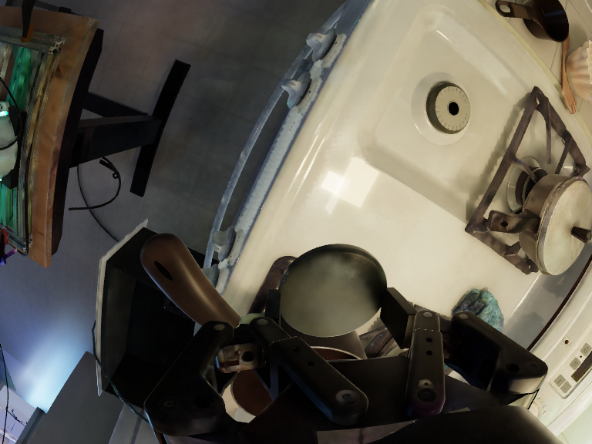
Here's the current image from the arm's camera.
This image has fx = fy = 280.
How far back from the lens is the small dark pan at [535, 18]?
(A) 137 mm (B) 209 mm (C) 484 mm (D) 318 mm
Answer:
(B) 209 mm
Let me know whether the grate at [555, 122] is farther from the camera than 750 mm.
(A) Yes (B) No
Answer:
(B) No
does the camera sit more than 230 mm from the blue-grey bar at [293, 70]
(A) No (B) Yes
Answer:
(B) Yes
